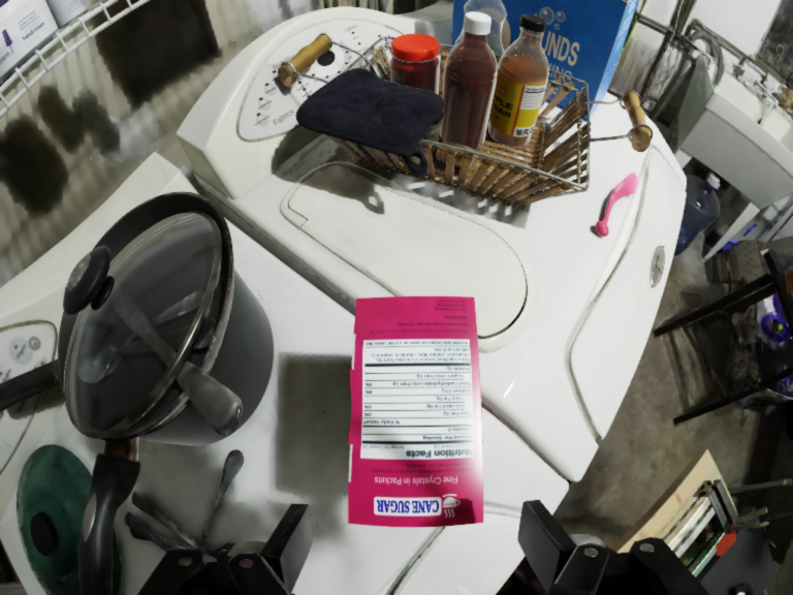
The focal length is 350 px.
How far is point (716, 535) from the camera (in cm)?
28.5
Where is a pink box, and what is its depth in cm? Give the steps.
Location: (392, 388)
Endpoints: (351, 412), (482, 412)
Span in the image = 482 - 351 = 131 px
True span ≈ 6.7 cm
Depth = focal length * true span / span in the image = 350 * 6.7 / 131 = 17.9 cm
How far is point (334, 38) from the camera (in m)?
0.427
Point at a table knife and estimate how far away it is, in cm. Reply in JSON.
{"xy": [205, 387], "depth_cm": 15.7}
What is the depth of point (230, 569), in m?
0.070
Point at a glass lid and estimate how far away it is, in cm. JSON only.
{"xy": [131, 317], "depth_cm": 16.7}
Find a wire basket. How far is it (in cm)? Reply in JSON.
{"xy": [516, 178], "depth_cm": 42.6}
